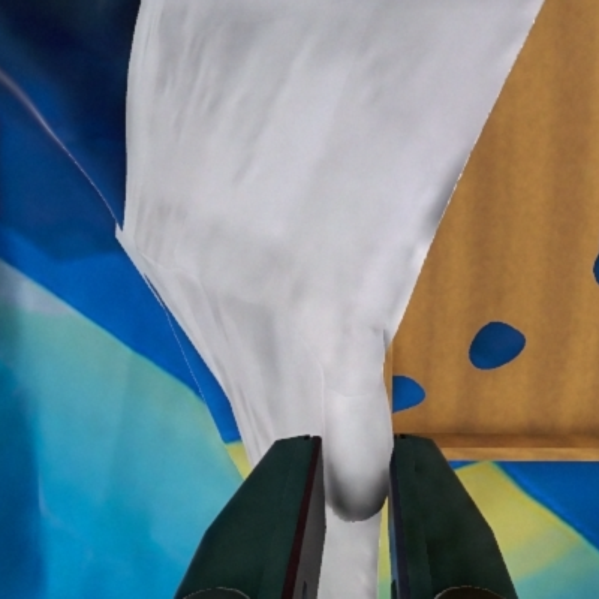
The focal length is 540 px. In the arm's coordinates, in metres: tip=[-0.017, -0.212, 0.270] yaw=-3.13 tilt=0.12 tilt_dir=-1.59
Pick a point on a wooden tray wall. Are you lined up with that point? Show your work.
Wooden tray wall: pixel (481, 449)
Where the gripper would land: (366, 258)
Offset right in the image ≈ 0.065 m
Offset up in the image ≈ -0.106 m
Image right, in the arm's axes = (cos(yaw), sin(yaw)) = (cos(-3.13), sin(-3.13)) = (-1.000, -0.012)
Image up, in the arm's axes = (-sin(yaw), cos(yaw)) = (0.012, -1.000)
Move = offset right × image right + offset up × image up = 0.065 × (-1.000, -0.012) + (-0.106) × (0.012, -1.000) = (-0.066, 0.105) m
Goal = tip + move = (-0.017, -0.212) + (-0.066, 0.105) = (-0.083, -0.107) m
Length of the move = √((-0.066)² + 0.105²) = 0.124 m
Lined up (within 0.02 m)? 0.124 ≥ 0.02, so no
